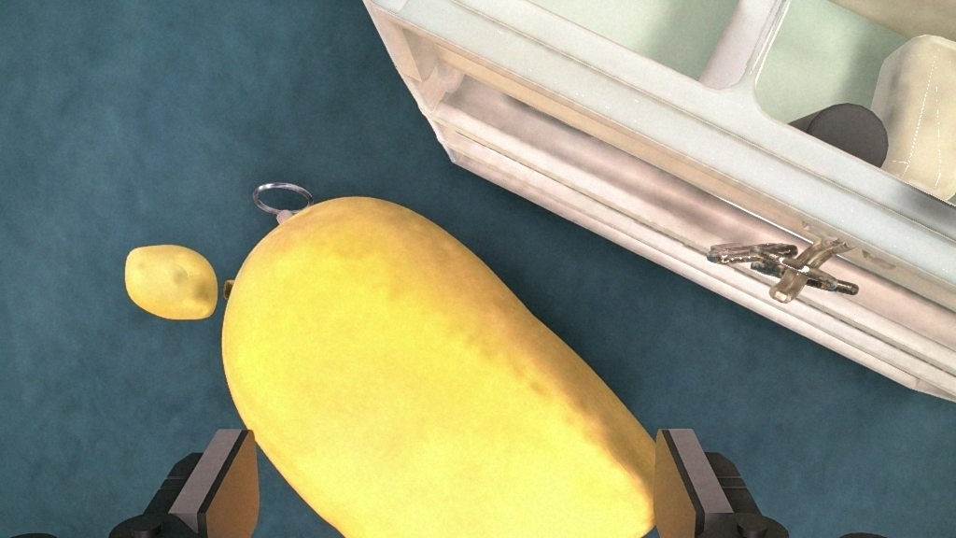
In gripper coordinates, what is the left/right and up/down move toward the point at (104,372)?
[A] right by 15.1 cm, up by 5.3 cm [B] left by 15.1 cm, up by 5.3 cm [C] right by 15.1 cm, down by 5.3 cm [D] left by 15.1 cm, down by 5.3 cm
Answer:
[D] left by 15.1 cm, down by 5.3 cm
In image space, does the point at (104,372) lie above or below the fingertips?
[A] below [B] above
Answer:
[B] above
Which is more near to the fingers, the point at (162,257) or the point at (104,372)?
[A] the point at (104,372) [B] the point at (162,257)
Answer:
[B] the point at (162,257)
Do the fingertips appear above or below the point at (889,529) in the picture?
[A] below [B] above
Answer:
[B] above
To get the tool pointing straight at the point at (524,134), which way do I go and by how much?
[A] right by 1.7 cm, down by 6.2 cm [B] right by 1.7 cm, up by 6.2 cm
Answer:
[B] right by 1.7 cm, up by 6.2 cm
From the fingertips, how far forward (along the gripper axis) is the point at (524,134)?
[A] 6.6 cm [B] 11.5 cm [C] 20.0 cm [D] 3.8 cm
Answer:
[A] 6.6 cm
